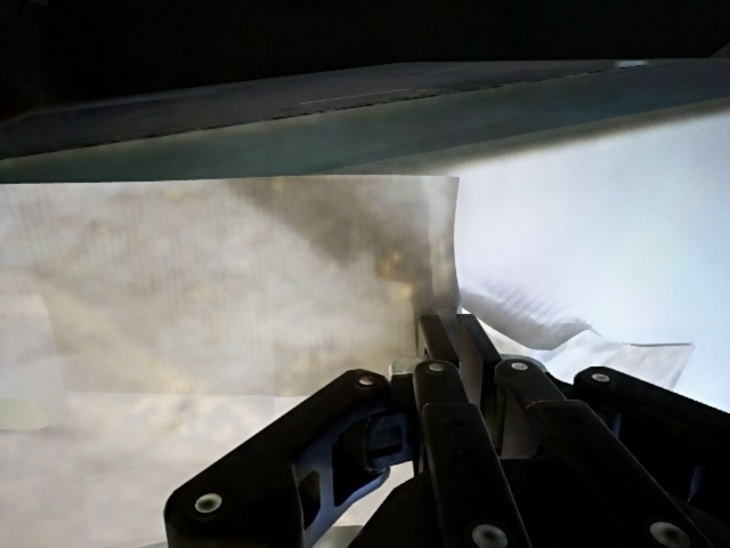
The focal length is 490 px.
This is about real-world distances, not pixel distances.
How long would a straight line from point <404, 453> to point <601, 122> be? Use a full sentence.
The estimated distance from point <601, 122> to point <404, 453> is 0.207 m.
In the actual world, point <633, 472> is how far from point <601, 309>? Use a full sentence.
A straight line from point <633, 472> to point <601, 309> would be 0.215 m long.
What depth does the camera see point <601, 122> at? Use a full sentence.
Along the camera's viewing axis, point <601, 122> is 0.247 m out.
Which is more close to camera, point <416, 386> or point <633, 472>? Use a full sentence.
Looking at point <416, 386> and point <633, 472>, what sits nearer the lens is point <633, 472>.
From where this photo was taken, how far away is point <375, 163>? Use a full sentence.
Point <375, 163> appears at a camera distance of 0.210 m.
